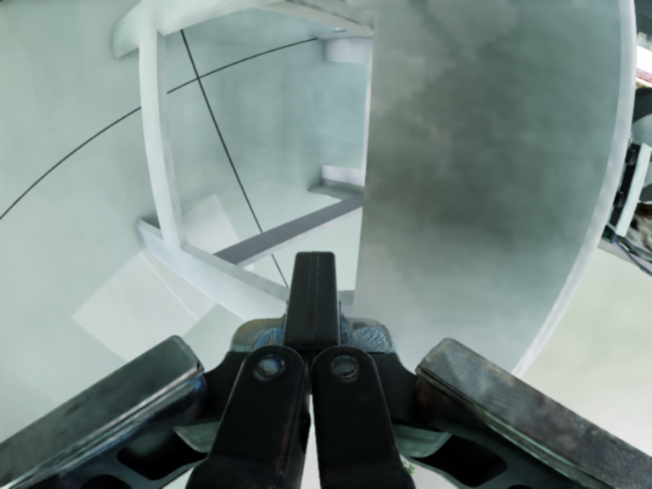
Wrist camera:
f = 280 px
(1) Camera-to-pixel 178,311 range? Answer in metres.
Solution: 0.419 meters
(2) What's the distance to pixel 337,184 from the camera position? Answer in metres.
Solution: 0.549 meters
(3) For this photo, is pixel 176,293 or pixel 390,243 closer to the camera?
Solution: Pixel 390,243
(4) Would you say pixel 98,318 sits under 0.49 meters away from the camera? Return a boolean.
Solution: True
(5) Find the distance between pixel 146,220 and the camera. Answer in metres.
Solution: 0.333 meters
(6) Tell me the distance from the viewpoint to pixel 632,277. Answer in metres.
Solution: 0.332 meters
